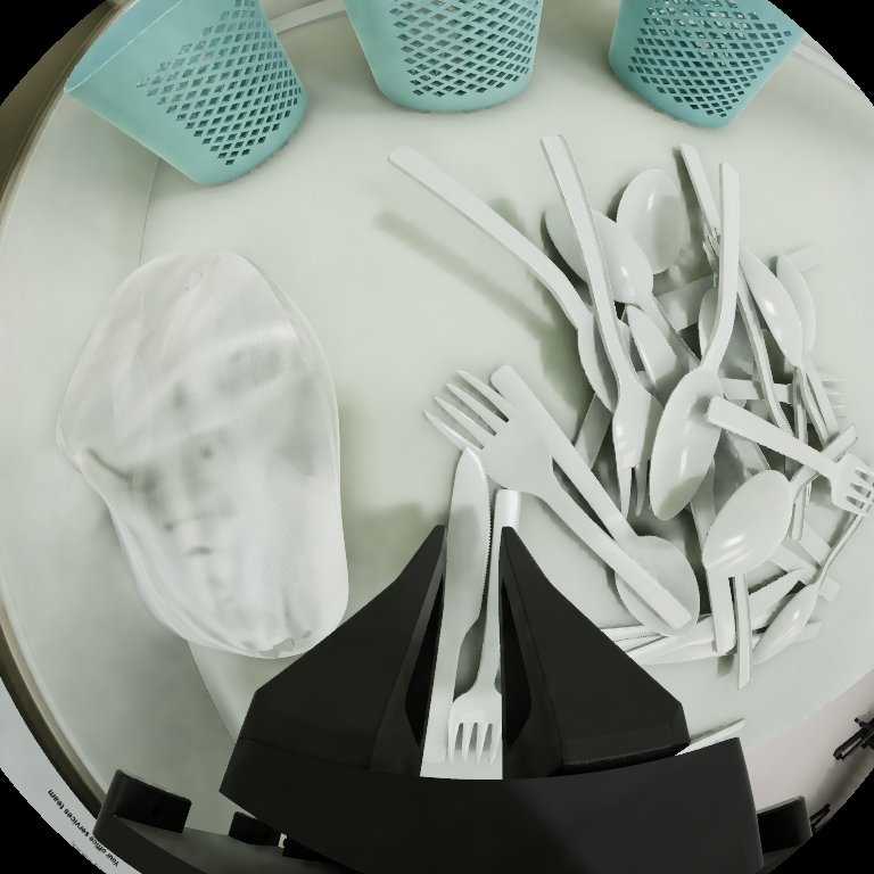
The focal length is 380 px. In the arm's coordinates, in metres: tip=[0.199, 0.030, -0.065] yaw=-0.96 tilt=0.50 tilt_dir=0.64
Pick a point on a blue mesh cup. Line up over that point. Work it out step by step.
Blue mesh cup: pixel (264, 123)
Where the gripper would land: (474, 519)
Error right in the picture ≈ -0.098 m
Error up in the picture ≈ 0.181 m
Picture right, in the arm's axes = (cos(yaw), sin(yaw)) = (cos(-0.96), sin(-0.96)) = (0.574, -0.819)
Picture up, in the arm's axes = (-sin(yaw), cos(yaw)) = (0.819, 0.574)
Move = error right × picture right + error up × picture up = -0.098 × (0.574, -0.819) + 0.181 × (0.819, 0.574) = (0.092, 0.184) m
Target = tip + move = (0.199, 0.030) + (0.092, 0.184) = (0.291, 0.214) m
Distance to move = √(0.092² + 0.184²) = 0.206 m
Lined up already (within 0.02 m)? 0.206 ≥ 0.02, so no
